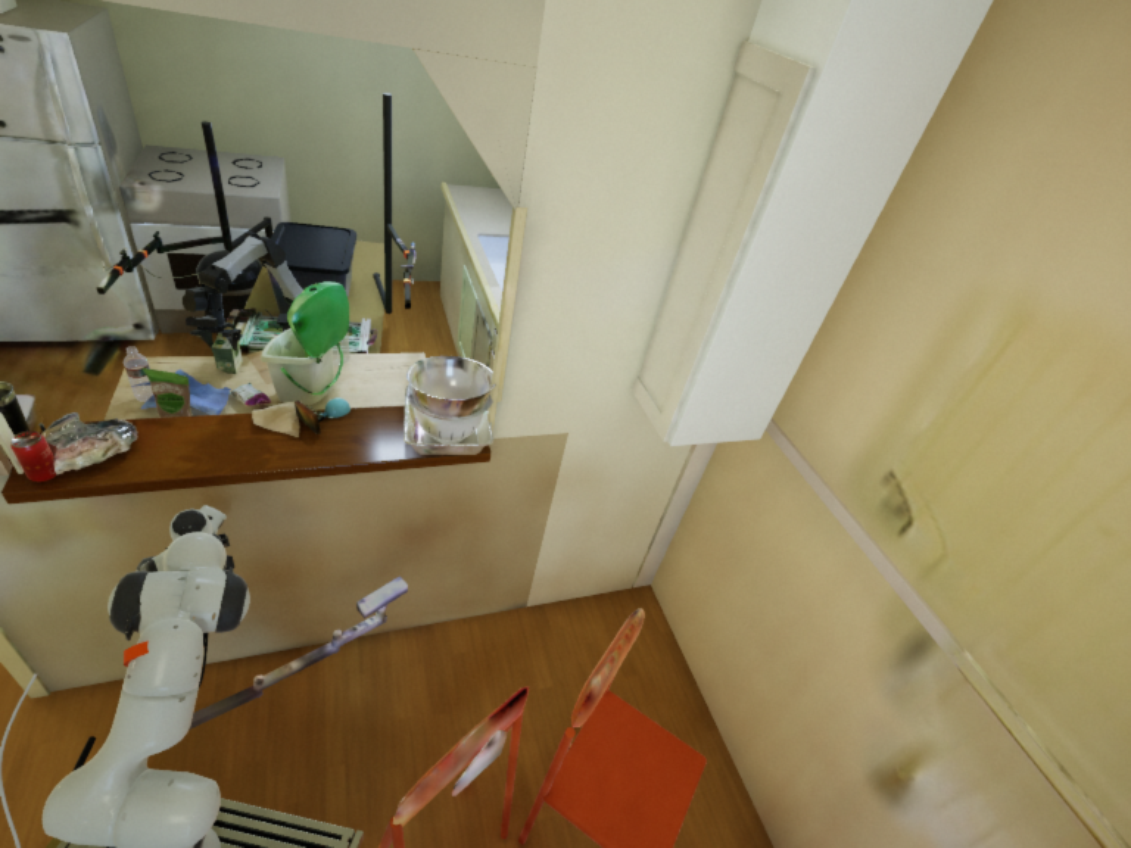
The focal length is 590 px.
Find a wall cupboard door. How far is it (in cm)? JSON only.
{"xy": [763, 142], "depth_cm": 130.1}
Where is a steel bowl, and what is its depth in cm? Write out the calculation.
Pixel: (469, 387)
Opposite edges: (411, 387), (494, 387)
Size in pixels = 494 - 411 = 83 px
True size ≈ 25.4 cm
Distance = focal length × true size / size in pixels = 590 × 25.4 / 83 = 180.6 cm
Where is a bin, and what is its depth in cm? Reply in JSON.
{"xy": [323, 324], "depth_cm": 191.9}
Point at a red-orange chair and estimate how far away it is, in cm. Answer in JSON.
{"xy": [595, 783], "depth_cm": 173.6}
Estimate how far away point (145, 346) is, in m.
3.534
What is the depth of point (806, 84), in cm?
118.5
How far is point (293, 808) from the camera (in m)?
1.935
